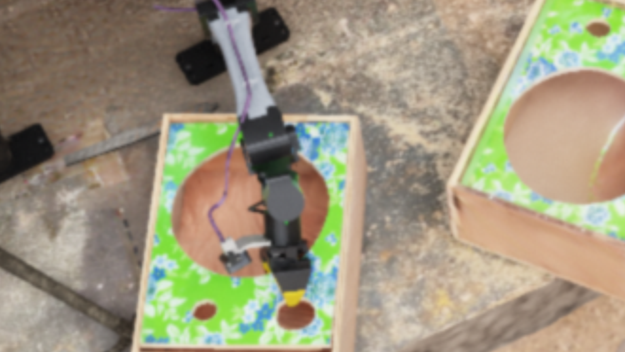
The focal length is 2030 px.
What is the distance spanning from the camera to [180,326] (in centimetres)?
308.9

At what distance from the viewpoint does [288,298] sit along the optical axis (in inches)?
120.73

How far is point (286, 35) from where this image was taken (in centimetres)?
354.7

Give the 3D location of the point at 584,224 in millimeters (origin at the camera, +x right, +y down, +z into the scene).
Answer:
(421, 75, 3142)

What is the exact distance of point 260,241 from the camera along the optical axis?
3073 mm

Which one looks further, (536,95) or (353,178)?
(536,95)

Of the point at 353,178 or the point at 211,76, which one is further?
the point at 211,76

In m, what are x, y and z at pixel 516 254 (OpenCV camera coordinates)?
(0.330, 0.127, 3.289)

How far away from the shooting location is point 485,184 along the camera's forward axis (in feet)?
10.48

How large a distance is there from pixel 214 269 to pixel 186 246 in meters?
0.07

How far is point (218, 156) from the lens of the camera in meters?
3.39

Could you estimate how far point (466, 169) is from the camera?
3220 millimetres

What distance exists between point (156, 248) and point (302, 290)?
0.26 metres

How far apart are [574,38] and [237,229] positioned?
64.2 centimetres

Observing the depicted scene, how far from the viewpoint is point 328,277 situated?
3.10 m

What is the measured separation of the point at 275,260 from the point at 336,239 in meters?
0.13

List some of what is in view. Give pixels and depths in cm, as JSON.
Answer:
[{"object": "floral speaker box", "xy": [553, 150], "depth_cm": 339.5}]

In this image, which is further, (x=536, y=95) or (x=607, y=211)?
(x=536, y=95)
